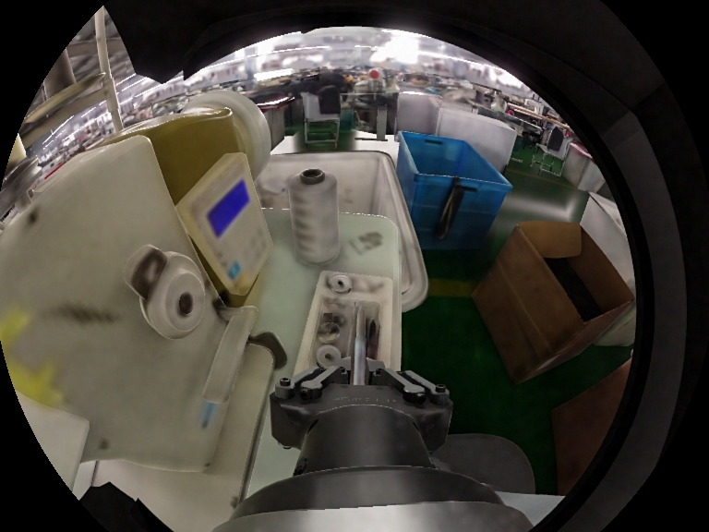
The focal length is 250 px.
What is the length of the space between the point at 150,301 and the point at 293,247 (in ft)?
0.831

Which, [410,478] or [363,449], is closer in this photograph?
[410,478]

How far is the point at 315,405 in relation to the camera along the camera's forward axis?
0.338ft

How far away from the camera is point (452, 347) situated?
3.341 feet

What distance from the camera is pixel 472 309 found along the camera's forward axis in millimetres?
1162

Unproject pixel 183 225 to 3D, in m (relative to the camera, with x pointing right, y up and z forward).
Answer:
(-0.108, 0.025, 0.131)

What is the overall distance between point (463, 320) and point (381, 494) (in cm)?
123.2

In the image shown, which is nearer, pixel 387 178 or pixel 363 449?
pixel 363 449

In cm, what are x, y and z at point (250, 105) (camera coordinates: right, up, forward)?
(-9.5, 14.7, 18.3)

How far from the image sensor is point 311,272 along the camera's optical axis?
31.3cm

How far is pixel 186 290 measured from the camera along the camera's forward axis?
11.7 centimetres

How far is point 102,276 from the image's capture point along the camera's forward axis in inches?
2.86

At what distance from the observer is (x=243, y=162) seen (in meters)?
0.168

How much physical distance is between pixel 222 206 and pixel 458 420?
1031 mm

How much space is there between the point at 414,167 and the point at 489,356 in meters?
0.969

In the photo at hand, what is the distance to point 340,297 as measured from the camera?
0.286 meters

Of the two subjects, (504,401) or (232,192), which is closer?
(232,192)
